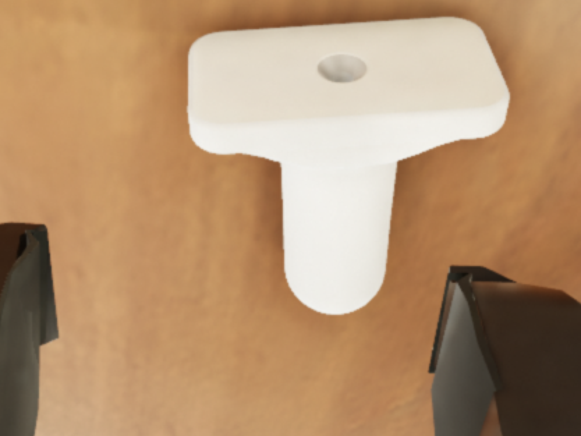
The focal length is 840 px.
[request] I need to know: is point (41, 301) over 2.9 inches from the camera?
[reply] yes
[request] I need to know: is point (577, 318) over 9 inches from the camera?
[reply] no
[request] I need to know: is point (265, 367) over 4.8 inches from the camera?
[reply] yes
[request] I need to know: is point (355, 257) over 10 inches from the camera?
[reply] no
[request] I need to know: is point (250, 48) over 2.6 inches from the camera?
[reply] yes
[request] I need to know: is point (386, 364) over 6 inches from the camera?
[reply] yes
